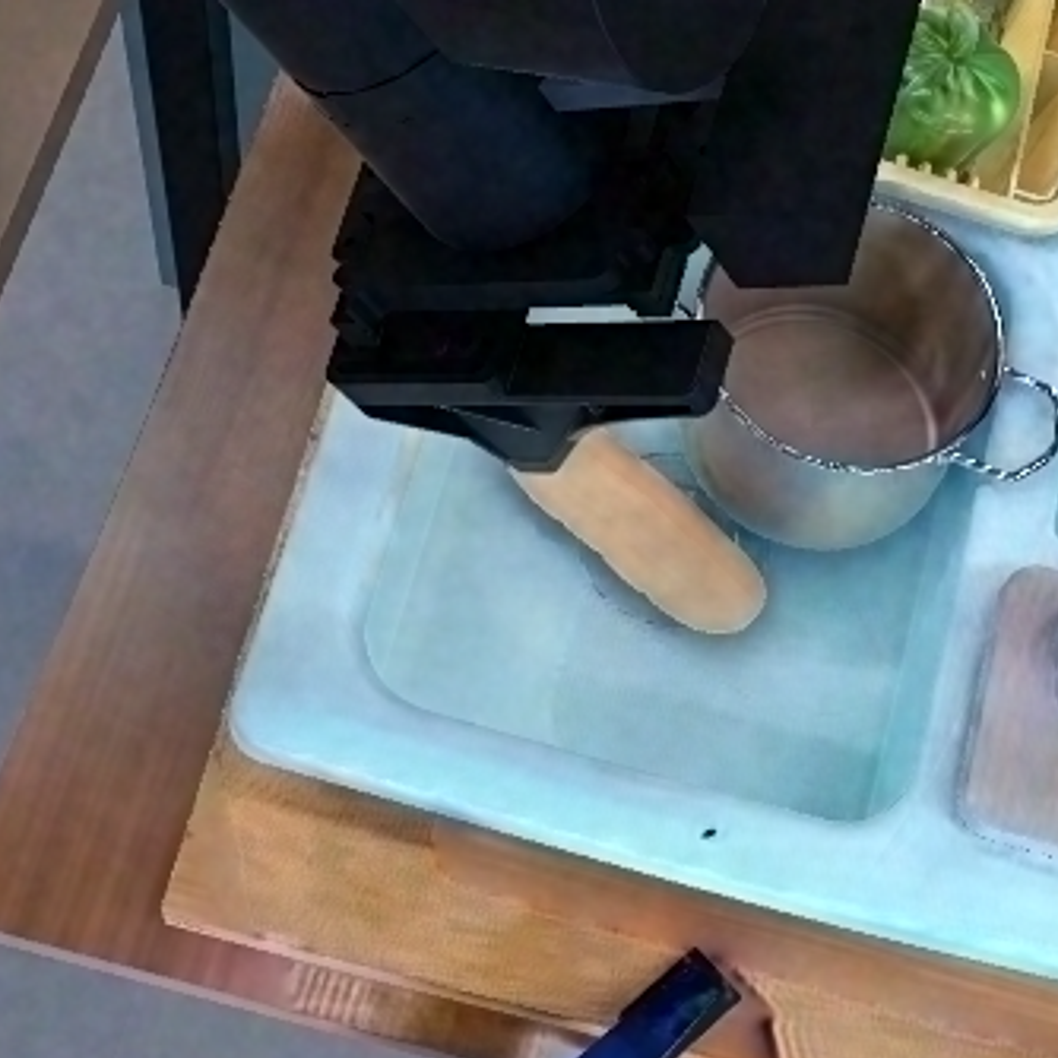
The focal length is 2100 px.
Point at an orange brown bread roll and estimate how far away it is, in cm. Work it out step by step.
Pixel: (638, 536)
Opposite edges: (610, 563), (674, 488)
Size in the image = √((674 - 610)² + (563 - 488)²) = 99 px
Actual size ≈ 3.1 cm
Distance from the camera = focal length × actual size / size in the image = 2100 × 3.1 / 99 = 65.8 cm
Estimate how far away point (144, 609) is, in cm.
67.7
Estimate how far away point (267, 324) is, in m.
0.718
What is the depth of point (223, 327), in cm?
71.5
